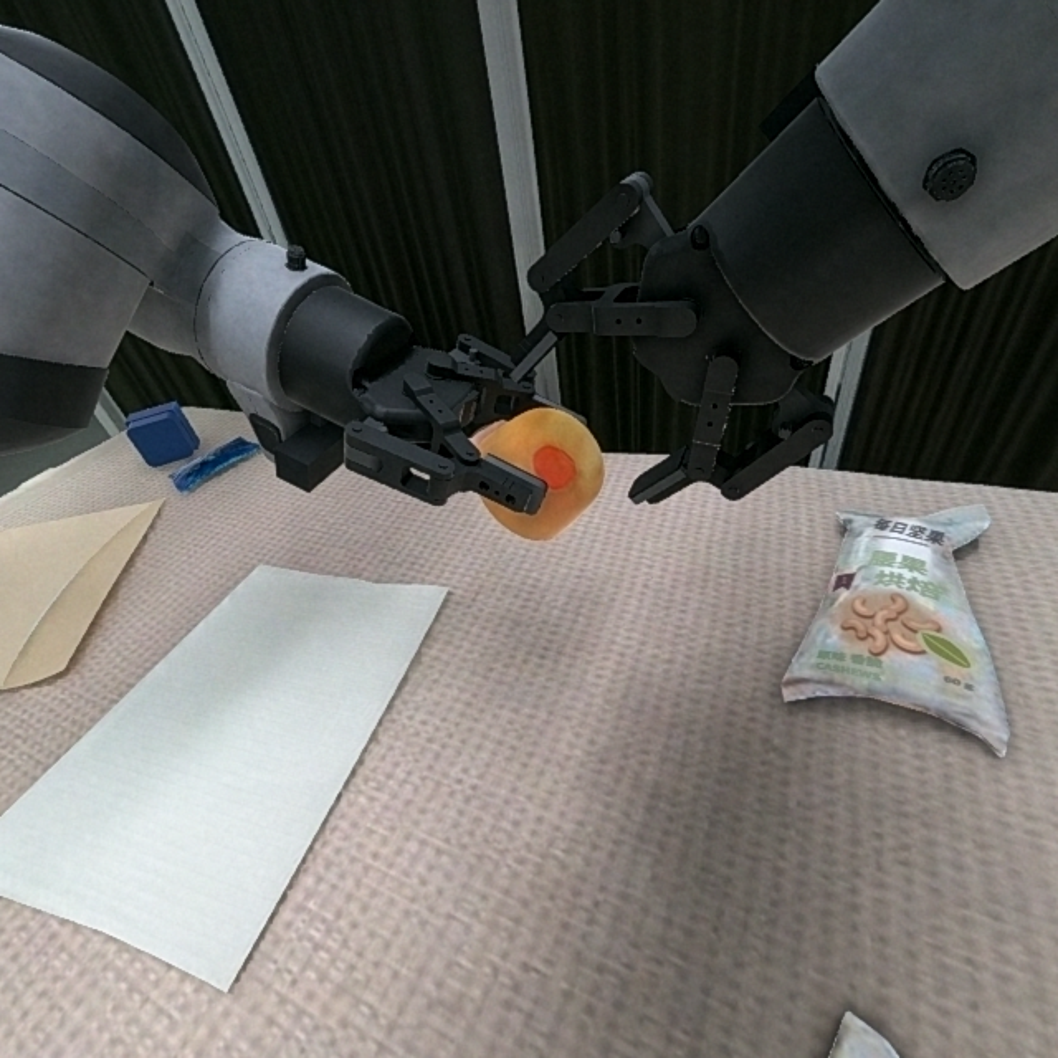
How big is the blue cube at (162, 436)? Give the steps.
Physical size ~ 8.0 cm
Endpoints: (153, 407), (170, 462)
Size in the image = sqrt((170 - 153)**2 + (462 - 407)**2) = 58 px
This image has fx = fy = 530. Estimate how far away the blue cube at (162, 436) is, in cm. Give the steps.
Depth = focal length * physical size / size in the image = 530 * 8.0 / 58 = 73.1 cm
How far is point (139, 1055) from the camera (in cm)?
25.6
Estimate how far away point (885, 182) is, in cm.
14.8
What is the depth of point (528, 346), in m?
0.265
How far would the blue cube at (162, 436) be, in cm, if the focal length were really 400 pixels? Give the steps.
Depth = focal length * physical size / size in the image = 400 * 8.0 / 58 = 55.2 cm
